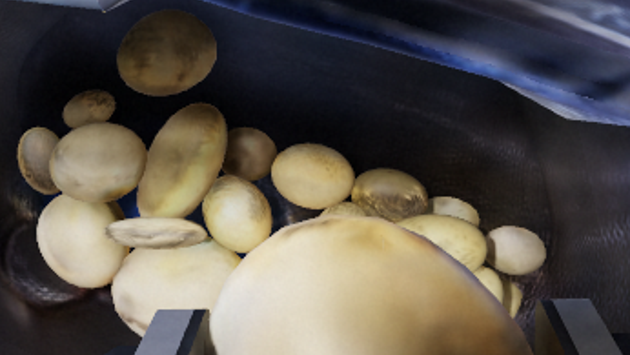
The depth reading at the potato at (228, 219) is 55 cm.
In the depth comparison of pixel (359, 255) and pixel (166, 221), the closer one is pixel (359, 255).
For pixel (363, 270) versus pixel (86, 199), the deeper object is pixel (86, 199).
